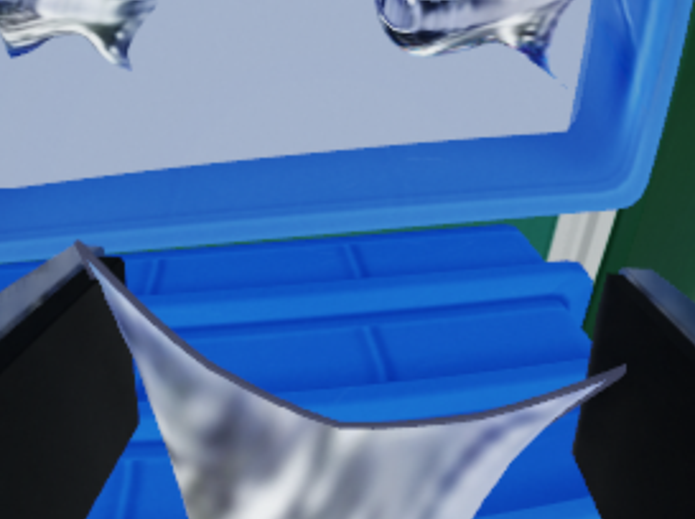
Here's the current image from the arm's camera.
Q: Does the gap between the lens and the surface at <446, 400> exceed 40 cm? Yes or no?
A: No
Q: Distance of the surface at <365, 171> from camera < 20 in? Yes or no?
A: Yes
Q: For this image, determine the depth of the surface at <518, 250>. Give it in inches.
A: It's roughly 15.0 in from the lens.
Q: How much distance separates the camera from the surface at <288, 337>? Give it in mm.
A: About 326 mm from the camera.
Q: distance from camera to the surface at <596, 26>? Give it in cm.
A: It's roughly 32.7 cm from the lens.
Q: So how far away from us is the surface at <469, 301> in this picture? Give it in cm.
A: It's 34.3 cm away.
